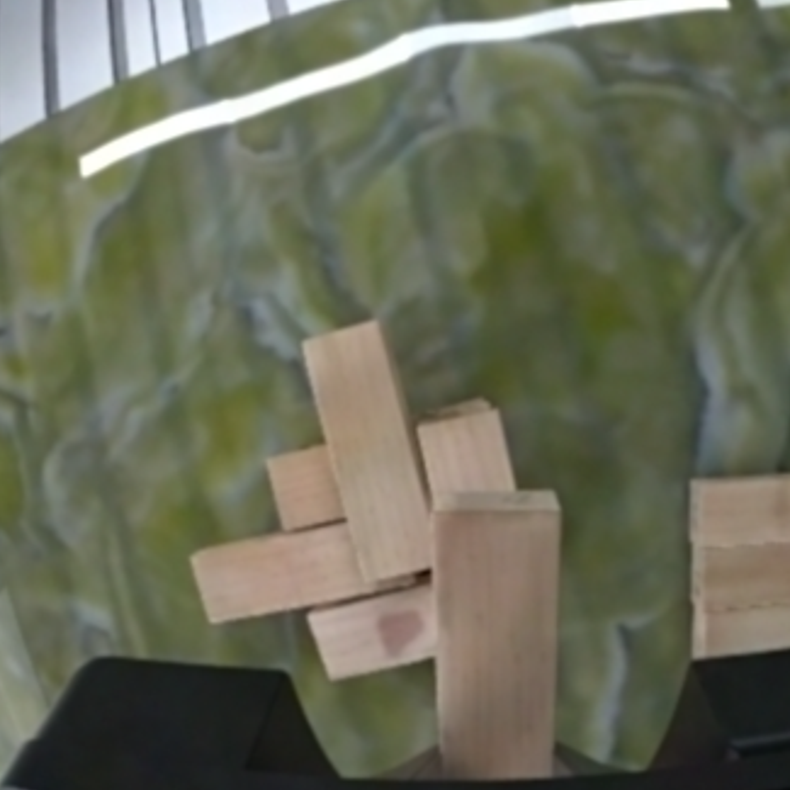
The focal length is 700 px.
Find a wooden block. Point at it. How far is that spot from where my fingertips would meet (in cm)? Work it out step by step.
Where the fingertips would meet: pixel (494, 757), depth ≈ 14.8 cm
Wooden block: pixel (514, 735), depth ≈ 13.3 cm
Forward = object depth - fingertip depth = 13.3 - 14.8 = -1.5 cm
Right of the fingertips ≈ 0.3 cm
Down from the fingertips ≈ -1.3 cm
Total distance = √(forward² + right² + down²) = √((-1.5)² + 0.3² + (-1.3)²) = 2.0 cm
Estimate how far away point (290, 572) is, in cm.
21.8
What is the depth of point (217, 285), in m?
0.265
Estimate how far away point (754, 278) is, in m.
0.256
